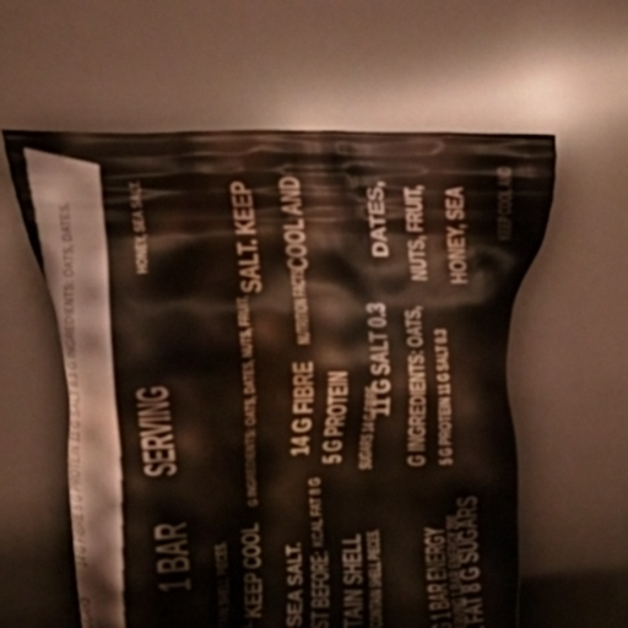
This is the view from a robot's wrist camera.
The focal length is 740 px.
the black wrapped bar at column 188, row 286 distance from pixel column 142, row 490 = 2.5 cm.
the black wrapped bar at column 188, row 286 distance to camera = 8.7 cm.
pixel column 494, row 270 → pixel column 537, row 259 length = 1.5 cm.
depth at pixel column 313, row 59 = 9.7 cm.
